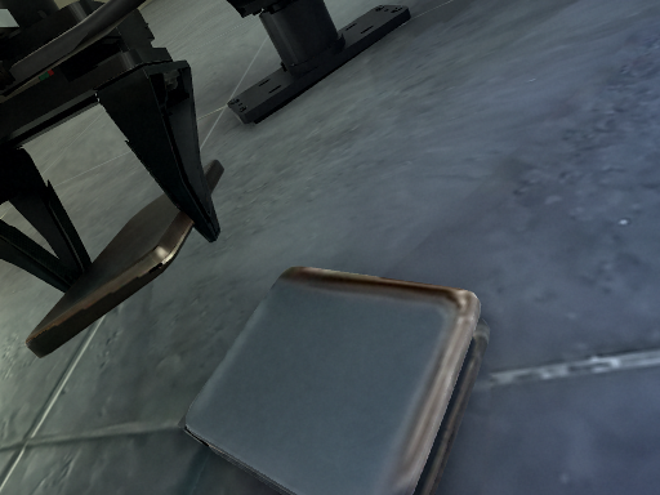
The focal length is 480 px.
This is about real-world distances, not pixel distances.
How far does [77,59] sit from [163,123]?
0.131ft

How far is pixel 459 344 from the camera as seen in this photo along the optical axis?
164 mm

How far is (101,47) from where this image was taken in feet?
0.693

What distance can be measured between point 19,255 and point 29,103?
2.84 inches

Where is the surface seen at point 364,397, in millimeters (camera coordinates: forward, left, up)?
(166, -12, -52)

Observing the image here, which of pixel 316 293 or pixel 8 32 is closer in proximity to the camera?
pixel 8 32

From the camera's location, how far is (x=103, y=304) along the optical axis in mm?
177

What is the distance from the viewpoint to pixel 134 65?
0.168 meters

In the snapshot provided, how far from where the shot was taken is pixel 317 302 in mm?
211

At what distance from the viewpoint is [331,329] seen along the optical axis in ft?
0.642

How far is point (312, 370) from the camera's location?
18.5cm

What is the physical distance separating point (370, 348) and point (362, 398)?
2.0 cm

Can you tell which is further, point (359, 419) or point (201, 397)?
point (201, 397)

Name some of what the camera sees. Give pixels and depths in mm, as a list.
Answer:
- grey rounded rectangular block [368, 364]: 175 mm

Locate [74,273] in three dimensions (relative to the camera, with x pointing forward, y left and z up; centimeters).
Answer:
(22.9, 12.1, -1.3)

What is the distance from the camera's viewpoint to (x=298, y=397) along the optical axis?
0.179 meters

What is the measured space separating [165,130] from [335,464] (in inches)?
5.26

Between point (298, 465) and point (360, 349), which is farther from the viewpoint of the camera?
point (360, 349)
